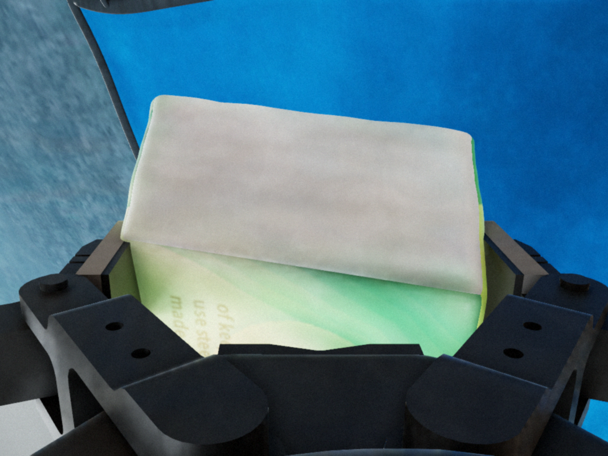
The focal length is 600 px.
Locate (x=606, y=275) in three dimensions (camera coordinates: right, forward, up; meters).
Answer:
(0.130, 0.263, -0.020)

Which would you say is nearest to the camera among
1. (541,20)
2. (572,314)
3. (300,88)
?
(572,314)

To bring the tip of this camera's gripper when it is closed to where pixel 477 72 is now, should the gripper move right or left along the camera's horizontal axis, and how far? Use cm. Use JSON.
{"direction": "right", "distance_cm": 6.9}

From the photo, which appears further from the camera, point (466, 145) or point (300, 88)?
point (300, 88)

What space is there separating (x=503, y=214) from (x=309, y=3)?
126mm

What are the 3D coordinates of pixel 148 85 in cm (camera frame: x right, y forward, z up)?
(-8.6, 32.9, 7.9)

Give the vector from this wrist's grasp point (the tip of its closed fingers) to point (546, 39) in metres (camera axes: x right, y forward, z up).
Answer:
(0.089, 0.065, 0.076)

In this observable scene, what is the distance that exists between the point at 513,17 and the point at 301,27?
0.09 meters

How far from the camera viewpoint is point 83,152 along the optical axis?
1.300 ft

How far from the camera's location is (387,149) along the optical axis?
15.7 cm

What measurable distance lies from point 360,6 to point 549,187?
0.358ft

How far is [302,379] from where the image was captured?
0.08 meters

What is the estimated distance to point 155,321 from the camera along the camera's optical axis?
0.08 metres

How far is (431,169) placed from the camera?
15.3 cm

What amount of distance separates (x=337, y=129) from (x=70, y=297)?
89 millimetres

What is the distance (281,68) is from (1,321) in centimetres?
20.6

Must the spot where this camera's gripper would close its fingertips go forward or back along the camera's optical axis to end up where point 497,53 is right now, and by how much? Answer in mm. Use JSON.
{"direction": "forward", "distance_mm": 75}

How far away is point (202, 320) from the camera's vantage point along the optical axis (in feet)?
0.46

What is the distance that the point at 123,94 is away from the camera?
34.5 centimetres

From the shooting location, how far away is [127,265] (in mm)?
129

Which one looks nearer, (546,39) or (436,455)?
(436,455)

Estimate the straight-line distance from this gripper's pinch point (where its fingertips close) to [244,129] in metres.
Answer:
0.04

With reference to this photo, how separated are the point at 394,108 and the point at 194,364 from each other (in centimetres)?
21.7

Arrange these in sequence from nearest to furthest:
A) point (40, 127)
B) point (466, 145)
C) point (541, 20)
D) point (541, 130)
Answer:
point (466, 145) → point (541, 20) → point (541, 130) → point (40, 127)

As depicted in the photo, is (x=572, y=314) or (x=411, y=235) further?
(x=411, y=235)

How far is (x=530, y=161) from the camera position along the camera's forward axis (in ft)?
0.83

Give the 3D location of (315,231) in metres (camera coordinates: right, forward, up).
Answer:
(0.002, 0.131, -0.001)
